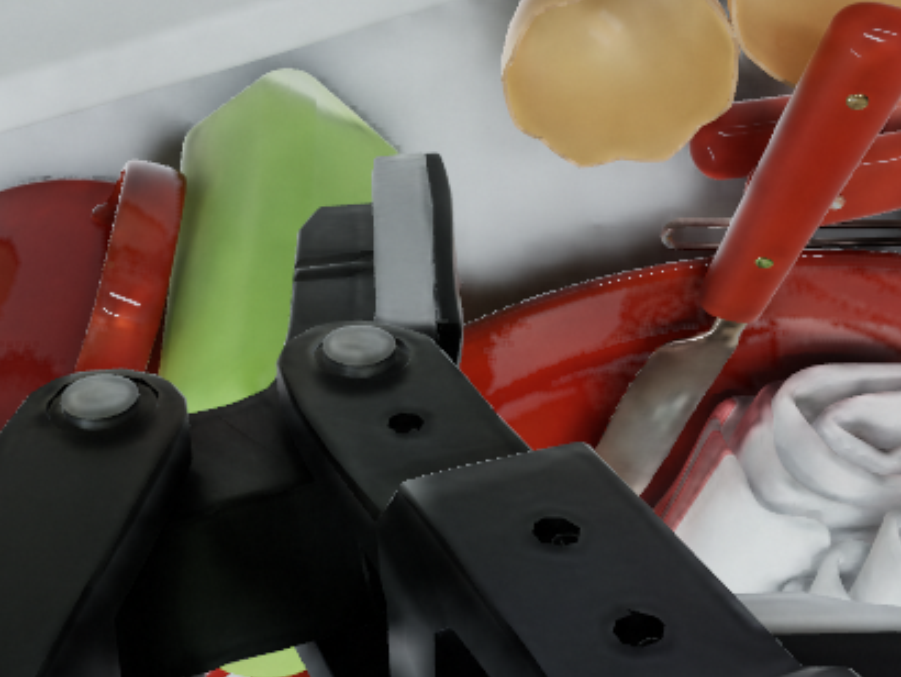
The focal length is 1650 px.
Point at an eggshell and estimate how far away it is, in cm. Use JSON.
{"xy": [585, 27], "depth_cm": 33.4}
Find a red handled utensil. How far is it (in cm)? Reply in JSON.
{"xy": [864, 40], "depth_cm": 28.1}
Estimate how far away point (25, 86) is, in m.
0.31
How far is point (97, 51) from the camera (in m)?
0.30
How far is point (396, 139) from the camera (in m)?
0.36
